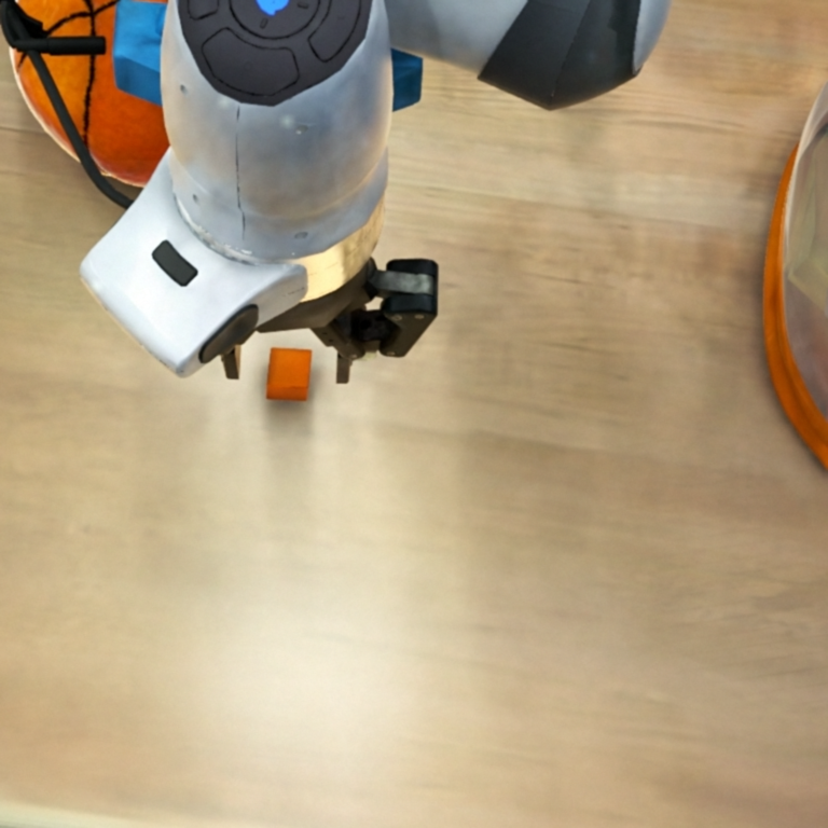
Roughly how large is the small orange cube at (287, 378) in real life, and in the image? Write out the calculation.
Real span ~ 2.6 cm
Edges: (286, 399), (290, 348)
Apparent span = sqrt((290 - 286)**2 + (399 - 348)**2) = 51 px
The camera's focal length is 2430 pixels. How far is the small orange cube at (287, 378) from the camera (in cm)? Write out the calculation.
Distance from the camera = focal length * real span / apparent span = 2430 * 2.6 / 51 = 123.9 cm
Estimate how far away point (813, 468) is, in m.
1.21
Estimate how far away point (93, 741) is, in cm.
114.0
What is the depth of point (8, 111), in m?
1.25
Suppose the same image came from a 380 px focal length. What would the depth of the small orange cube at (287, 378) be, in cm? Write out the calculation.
Distance from the camera = focal length * real span / apparent span = 380 * 2.6 / 51 = 19.4 cm
